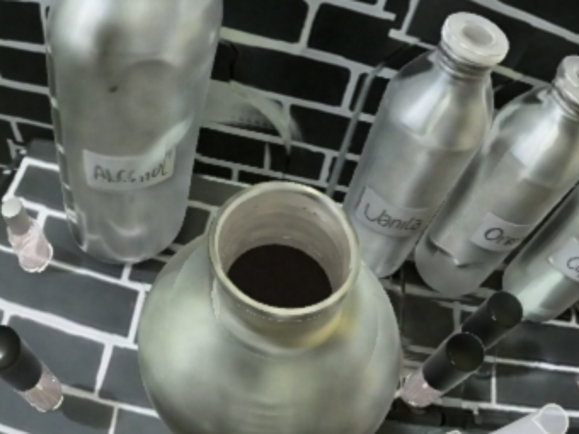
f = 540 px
Operator: camera to pixel x=84, y=174 distance pls
(in mm)
Robot: ~301 mm
Operator: camera to the big open silver bottle at x=266, y=380 distance pls
(in mm)
Robot: ~144 mm
Operator: camera to pixel x=465, y=77 distance pls
(in mm)
Robot: ~254 mm
Operator: camera to pixel x=189, y=394 distance pls
(in mm)
Robot: ~150 mm
Operator: camera to pixel x=194, y=9 distance pls
(in mm)
Robot: ~233 mm
